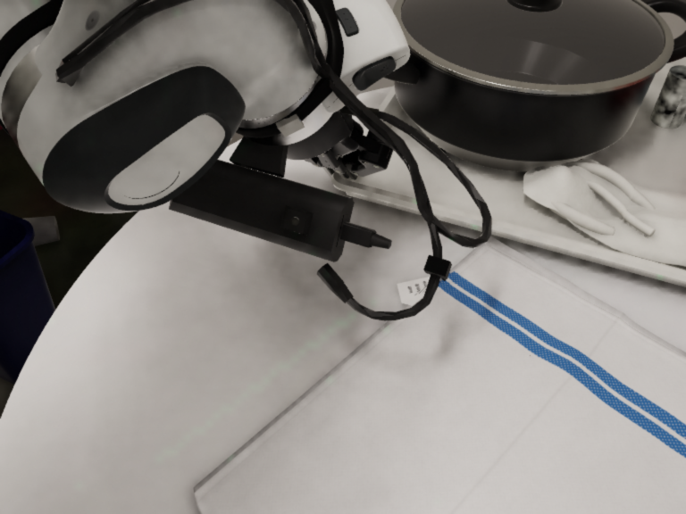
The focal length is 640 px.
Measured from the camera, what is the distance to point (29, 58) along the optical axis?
12.29 inches

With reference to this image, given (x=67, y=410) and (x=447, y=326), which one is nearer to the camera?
(x=67, y=410)

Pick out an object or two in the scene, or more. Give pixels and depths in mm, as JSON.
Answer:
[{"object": "black pot", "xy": [428, 102], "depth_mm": 595}]

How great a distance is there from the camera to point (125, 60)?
293 millimetres

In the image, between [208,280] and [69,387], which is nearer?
[69,387]

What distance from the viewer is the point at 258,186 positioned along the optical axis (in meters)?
0.422

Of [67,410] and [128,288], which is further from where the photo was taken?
[128,288]

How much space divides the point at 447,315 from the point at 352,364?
89 mm

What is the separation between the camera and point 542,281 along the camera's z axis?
1.729ft

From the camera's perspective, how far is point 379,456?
41.6cm

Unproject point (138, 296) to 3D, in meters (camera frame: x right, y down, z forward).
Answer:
(-0.165, 0.032, 0.516)

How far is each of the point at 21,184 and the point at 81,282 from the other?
1356mm

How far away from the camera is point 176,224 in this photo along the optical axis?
578mm

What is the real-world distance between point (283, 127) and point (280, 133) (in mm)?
13

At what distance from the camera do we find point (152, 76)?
0.304 m

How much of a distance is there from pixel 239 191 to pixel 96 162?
0.127 metres

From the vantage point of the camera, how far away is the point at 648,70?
21.59 inches

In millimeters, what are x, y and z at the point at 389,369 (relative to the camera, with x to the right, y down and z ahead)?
(33, 82, 463)
